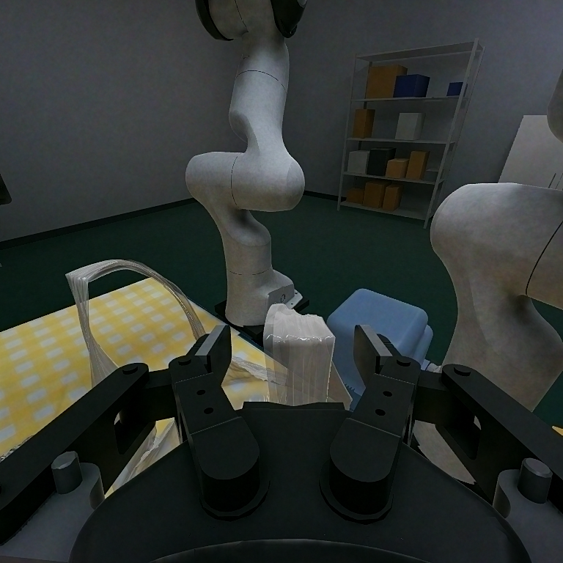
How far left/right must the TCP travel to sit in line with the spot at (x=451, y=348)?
22cm to the right
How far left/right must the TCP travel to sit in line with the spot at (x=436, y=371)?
24cm to the right
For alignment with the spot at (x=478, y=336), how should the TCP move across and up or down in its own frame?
22cm to the right, 7cm down
